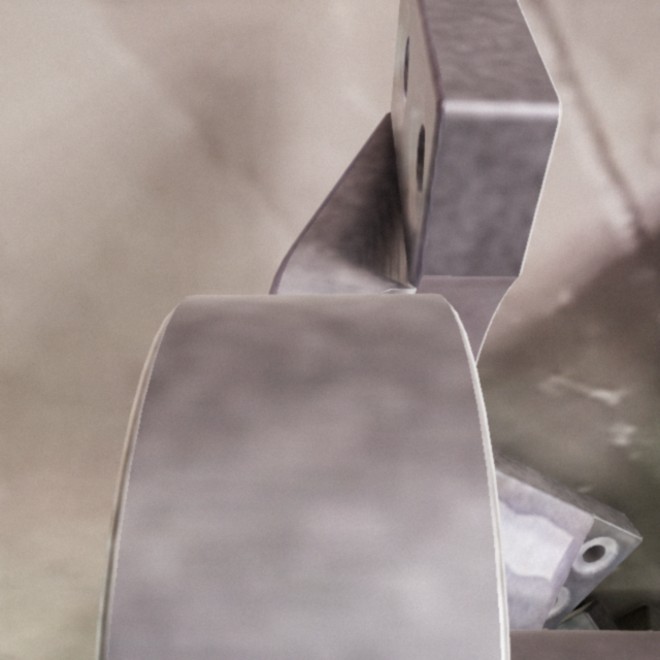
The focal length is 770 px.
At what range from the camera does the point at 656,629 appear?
0.42m

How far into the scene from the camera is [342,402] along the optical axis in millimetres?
44

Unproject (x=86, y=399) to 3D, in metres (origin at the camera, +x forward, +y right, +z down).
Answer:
(0.289, -0.091, 0.026)

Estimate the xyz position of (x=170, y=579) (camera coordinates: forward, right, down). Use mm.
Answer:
(39, -8, 12)

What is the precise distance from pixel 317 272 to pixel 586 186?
5.09 inches

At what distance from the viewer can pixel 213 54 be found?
0.641 ft

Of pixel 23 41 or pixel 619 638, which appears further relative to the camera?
pixel 23 41

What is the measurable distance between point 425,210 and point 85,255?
0.15m

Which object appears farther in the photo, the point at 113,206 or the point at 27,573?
the point at 27,573

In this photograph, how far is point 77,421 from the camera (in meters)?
0.30

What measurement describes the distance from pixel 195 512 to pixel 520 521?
0.959ft

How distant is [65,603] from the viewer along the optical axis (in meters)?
0.41

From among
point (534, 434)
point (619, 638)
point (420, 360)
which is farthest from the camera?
point (534, 434)

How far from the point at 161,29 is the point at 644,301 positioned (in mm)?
177

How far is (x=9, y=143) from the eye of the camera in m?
0.21

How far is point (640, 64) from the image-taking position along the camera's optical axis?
0.662 ft

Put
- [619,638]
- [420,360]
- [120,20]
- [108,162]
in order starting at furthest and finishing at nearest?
[108,162] → [120,20] → [619,638] → [420,360]

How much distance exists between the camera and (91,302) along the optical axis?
25.4 centimetres

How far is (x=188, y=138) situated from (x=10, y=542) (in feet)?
0.78

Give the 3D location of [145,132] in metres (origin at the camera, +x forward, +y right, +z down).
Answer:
(0.211, -0.050, -0.054)

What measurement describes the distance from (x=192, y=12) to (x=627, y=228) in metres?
0.14

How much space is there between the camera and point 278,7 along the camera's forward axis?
0.19 meters

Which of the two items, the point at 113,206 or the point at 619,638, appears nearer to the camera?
the point at 619,638
